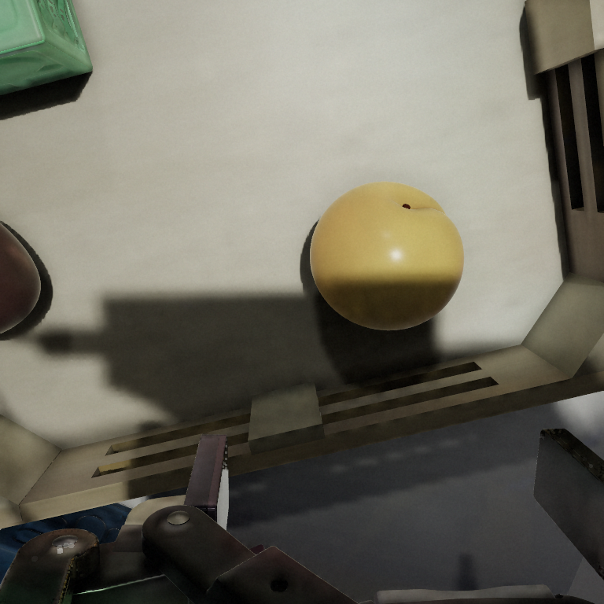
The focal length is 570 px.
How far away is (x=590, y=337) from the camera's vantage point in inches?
8.84

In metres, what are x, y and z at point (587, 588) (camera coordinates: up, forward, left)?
(-0.475, 0.941, -0.473)

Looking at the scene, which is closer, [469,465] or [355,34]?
[355,34]

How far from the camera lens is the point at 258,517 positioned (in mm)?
288

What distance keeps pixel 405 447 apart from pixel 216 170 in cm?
16.1

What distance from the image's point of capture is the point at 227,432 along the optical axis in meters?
0.24

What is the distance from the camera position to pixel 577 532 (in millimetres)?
137

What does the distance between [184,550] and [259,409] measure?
15.2 centimetres

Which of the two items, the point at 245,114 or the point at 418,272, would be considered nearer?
the point at 418,272

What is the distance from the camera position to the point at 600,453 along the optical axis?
289 mm

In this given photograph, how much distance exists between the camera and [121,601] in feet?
0.32

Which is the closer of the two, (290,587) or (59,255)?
(290,587)

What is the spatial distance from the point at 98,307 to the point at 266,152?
0.335 ft

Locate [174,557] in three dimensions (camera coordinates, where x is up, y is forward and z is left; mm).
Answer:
(-43, 96, 21)

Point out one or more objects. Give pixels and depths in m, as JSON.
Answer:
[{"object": "yellow round fruit", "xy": [418, 257], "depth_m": 0.196}]

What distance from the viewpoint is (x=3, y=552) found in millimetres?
226

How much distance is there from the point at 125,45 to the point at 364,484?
0.23 m

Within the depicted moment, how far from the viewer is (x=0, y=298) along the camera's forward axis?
0.689 feet
